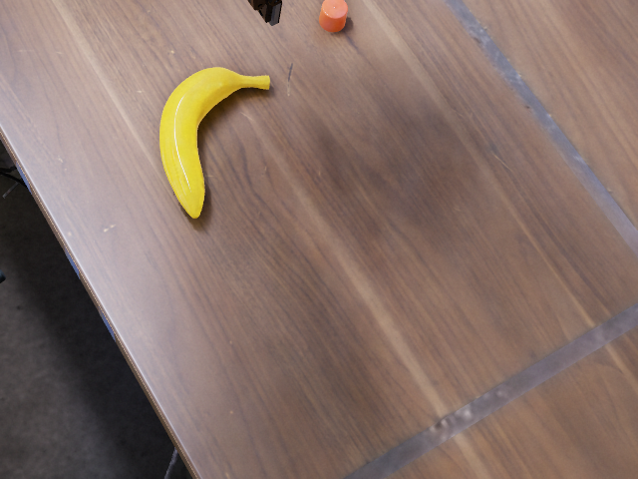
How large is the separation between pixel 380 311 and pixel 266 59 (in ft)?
0.940

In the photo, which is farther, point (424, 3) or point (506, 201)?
point (424, 3)

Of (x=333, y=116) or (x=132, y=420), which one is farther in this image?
(x=132, y=420)

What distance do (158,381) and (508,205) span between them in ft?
1.249

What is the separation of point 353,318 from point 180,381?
169 millimetres

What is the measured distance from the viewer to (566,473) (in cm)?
117.8

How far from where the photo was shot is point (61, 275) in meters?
2.124

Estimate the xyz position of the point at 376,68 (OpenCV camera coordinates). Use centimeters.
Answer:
(5.8, -17.2, 132.9)

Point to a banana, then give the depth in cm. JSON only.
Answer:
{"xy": [182, 117], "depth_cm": 124.4}

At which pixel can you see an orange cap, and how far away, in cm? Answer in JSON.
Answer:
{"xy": [333, 17], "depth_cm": 131.8}

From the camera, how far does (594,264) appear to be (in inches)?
49.86

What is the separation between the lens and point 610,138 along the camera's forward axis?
1326 mm

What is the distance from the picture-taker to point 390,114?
1309mm

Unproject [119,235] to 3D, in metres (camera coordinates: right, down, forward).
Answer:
(-0.185, -0.004, 1.223)

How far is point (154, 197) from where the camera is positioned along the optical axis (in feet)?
4.078

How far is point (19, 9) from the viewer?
51.57 inches

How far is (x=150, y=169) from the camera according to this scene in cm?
125.4

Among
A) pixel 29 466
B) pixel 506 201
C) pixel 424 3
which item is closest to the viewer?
pixel 506 201

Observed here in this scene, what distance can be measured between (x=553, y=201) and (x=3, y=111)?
53.8cm
